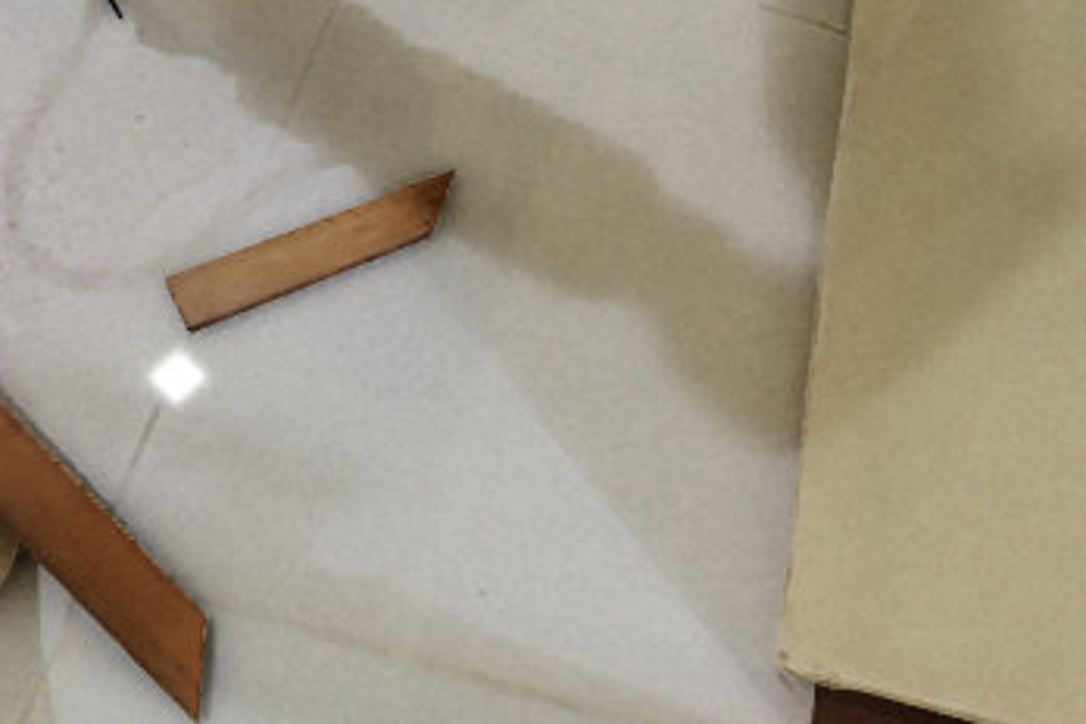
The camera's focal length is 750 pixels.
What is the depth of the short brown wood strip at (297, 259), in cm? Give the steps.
True span ≈ 16.4 cm
Endpoints: (177, 305), (442, 205)
Span in the image = √((442 - 177)² + (305 - 205)²) = 283 px
Depth = focal length × true span / span in the image = 750 × 16.4 / 283 = 43.5 cm
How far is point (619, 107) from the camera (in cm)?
52.0
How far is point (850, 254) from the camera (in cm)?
47.1
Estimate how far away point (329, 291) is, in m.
0.443
